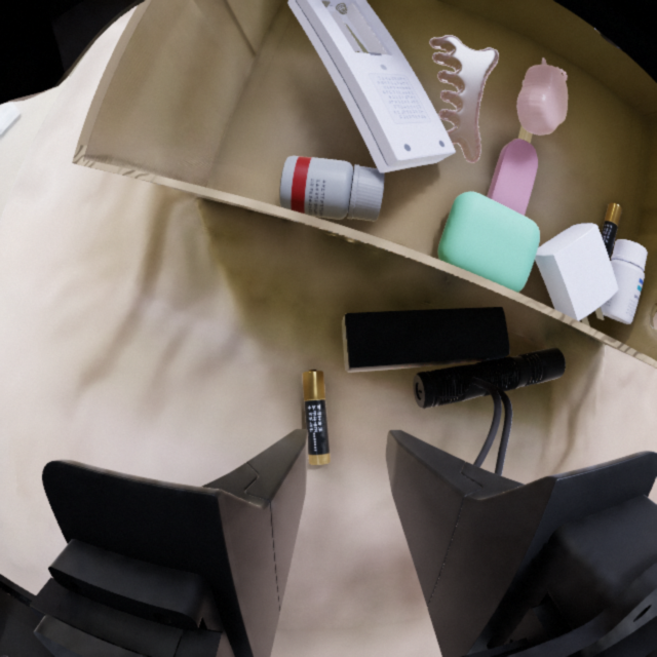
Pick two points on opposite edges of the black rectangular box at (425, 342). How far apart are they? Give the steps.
True size ≈ 2.7 cm
Edge pixels: (423, 310), (427, 366)
Size in the image = √((427 − 423)² + (366 − 310)²) = 56 px
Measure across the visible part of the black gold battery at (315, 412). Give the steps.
True size ≈ 4.4 cm
Edge pixels: (312, 369), (319, 464)
Size in the image = √((319 − 312)² + (464 − 369)²) = 95 px
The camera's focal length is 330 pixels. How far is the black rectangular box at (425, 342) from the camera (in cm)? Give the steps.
Depth = focal length × true size ÷ size in the image = 330 × 2.7 ÷ 56 = 15.9 cm
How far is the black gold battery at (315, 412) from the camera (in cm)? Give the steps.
Depth = focal length × true size ÷ size in the image = 330 × 4.4 ÷ 95 = 15.3 cm
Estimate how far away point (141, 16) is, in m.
0.07
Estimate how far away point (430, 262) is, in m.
0.08
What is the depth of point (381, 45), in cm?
13.3
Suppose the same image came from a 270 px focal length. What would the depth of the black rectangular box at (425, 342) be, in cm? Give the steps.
Depth = focal length × true size ÷ size in the image = 270 × 2.7 ÷ 56 = 13.0 cm
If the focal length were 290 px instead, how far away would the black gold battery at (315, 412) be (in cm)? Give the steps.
Depth = focal length × true size ÷ size in the image = 290 × 4.4 ÷ 95 = 13.4 cm
